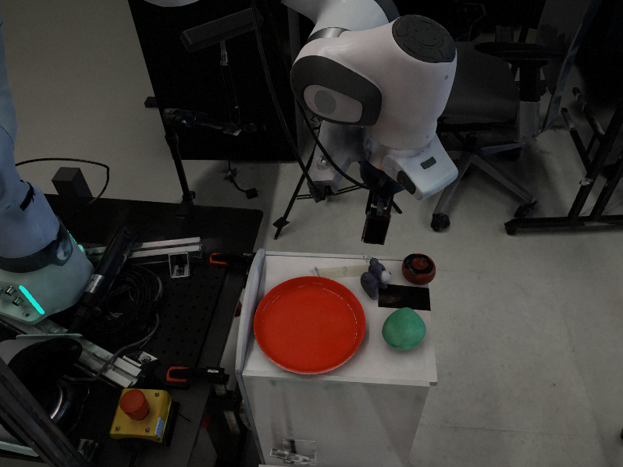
(1) Depth estimate for the yellow stop box at pixel (x=155, y=408), please.
a: 81.6 cm b: 114.7 cm c: 58.1 cm d: 161.2 cm
Solution: a
(2) What's the as-the-crow-flies distance from the green rounded toy at pixel (x=406, y=320) to the brown toy doughnut at pixel (x=413, y=264)?
a: 14.8 cm b: 9.4 cm
Solution: a
(3) Please report the distance between the lens and the brown toy doughnut at pixel (x=413, y=264).
a: 44.6 cm b: 90.4 cm
Solution: b
(4) Can you tell how far point (x=160, y=8) is from the camera?
a: 193.5 cm b: 110.6 cm c: 338.5 cm d: 592.3 cm
Solution: a
(5) Depth to point (x=583, y=460), please.
a: 77.8 cm b: 148.0 cm
Solution: b
(6) Roughly how far is the yellow stop box at pixel (x=155, y=408) from point (x=369, y=372) in the actual scene?
a: 85.8 cm b: 54.2 cm c: 135.7 cm d: 34.3 cm
Solution: d
(7) How far is point (x=208, y=263) from where the picture was taken?
a: 69.3 cm b: 108.1 cm
Solution: b
(8) Ranking point (x=619, y=422) and the green rounded toy at pixel (x=406, y=320) by distance from the camera, which comes out farther?
a: the green rounded toy at pixel (x=406, y=320) b: point (x=619, y=422)
Solution: b
